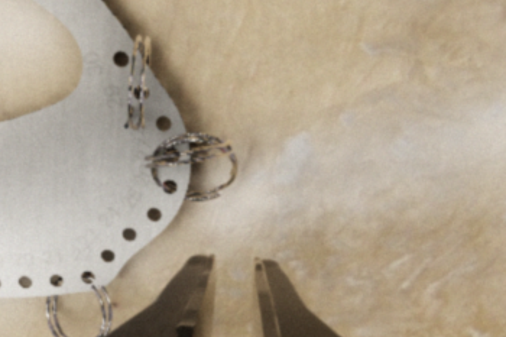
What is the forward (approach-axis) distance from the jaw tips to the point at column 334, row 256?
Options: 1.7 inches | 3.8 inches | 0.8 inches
0.8 inches

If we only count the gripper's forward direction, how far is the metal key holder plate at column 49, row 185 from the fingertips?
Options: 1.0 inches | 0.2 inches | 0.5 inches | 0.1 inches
1.0 inches

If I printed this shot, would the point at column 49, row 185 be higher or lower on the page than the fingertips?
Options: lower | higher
higher

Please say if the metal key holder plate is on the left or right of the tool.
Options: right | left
left

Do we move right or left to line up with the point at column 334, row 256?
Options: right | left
right

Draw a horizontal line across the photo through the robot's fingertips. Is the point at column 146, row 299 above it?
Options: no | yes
no

